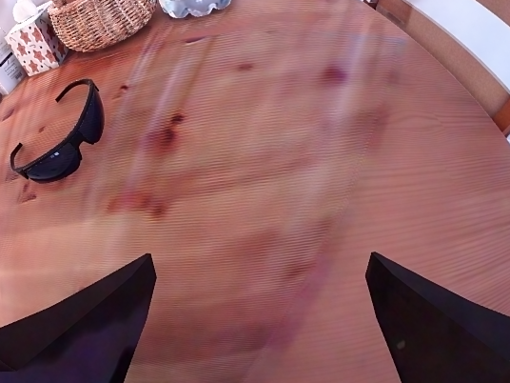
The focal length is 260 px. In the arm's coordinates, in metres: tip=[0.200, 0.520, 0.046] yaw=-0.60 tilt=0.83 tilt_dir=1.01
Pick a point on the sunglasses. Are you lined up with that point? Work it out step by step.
Sunglasses: pixel (64, 158)
Spot straight below the gripper: (265, 293)
Gap right in the image ~ -0.203 m
Gap up in the image ~ 0.108 m
Image right, in the arm's axes = (cos(yaw), sin(yaw)) = (cos(-0.60), sin(-0.60)) = (0.825, -0.565)
Image up, in the arm's axes = (-sin(yaw), cos(yaw)) = (0.565, 0.825)
Move = gap right * image right + gap up * image up = -0.203 * (0.825, -0.565) + 0.108 * (0.565, 0.825) = (-0.106, 0.204) m
Target = tip + move = (0.200, 0.520) + (-0.106, 0.204) = (0.094, 0.724) m
Distance to move = sqrt((-0.106)**2 + 0.204**2) = 0.230 m
Lined up (within 0.02 m)? 0.230 >= 0.02, so no
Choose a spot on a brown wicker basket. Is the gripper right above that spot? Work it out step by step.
Brown wicker basket: pixel (85, 10)
Spot straight below the gripper: (265, 293)
Gap right in the image ~ -0.266 m
Gap up in the image ~ 0.343 m
Image right, in the arm's axes = (cos(yaw), sin(yaw)) = (cos(-0.60), sin(-0.60)) = (0.825, -0.565)
Image up, in the arm's axes = (-sin(yaw), cos(yaw)) = (0.565, 0.825)
Move = gap right * image right + gap up * image up = -0.266 * (0.825, -0.565) + 0.343 * (0.565, 0.825) = (-0.026, 0.433) m
Target = tip + move = (0.200, 0.520) + (-0.026, 0.433) = (0.174, 0.953) m
Distance to move = sqrt((-0.026)**2 + 0.433**2) = 0.434 m
Lined up (within 0.02 m)? 0.434 >= 0.02, so no
